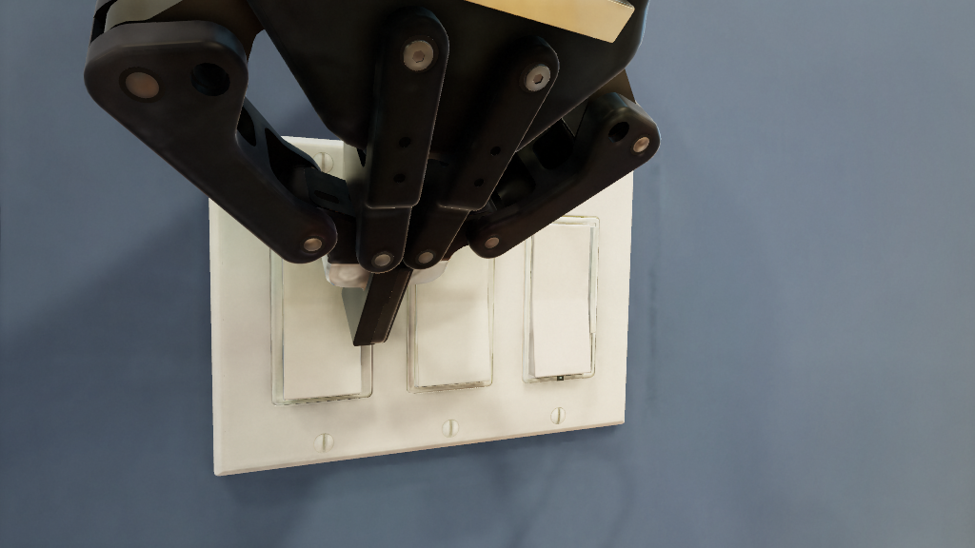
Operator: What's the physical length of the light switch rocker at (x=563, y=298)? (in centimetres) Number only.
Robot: 6.0
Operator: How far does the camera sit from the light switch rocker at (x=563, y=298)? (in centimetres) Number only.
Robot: 20.9
